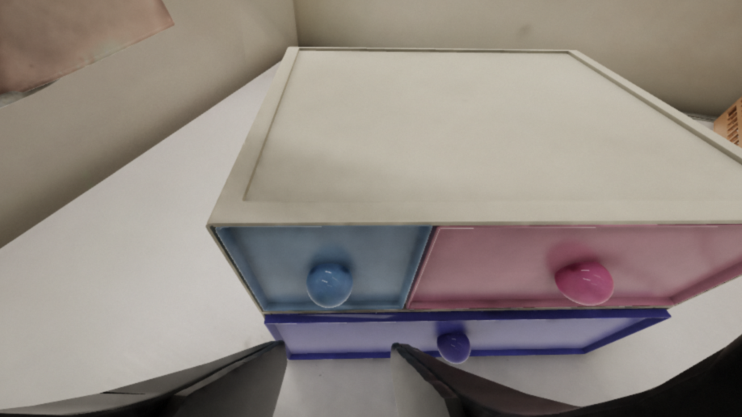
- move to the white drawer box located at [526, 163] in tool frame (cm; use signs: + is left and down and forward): [-8.0, -5.6, 3.8]
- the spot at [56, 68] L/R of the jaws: left
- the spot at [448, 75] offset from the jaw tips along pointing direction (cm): 12.0
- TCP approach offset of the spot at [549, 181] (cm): 2.8
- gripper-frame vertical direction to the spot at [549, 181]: up
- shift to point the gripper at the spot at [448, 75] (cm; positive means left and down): [-6.8, -9.4]
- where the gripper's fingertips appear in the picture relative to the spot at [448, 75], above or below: below
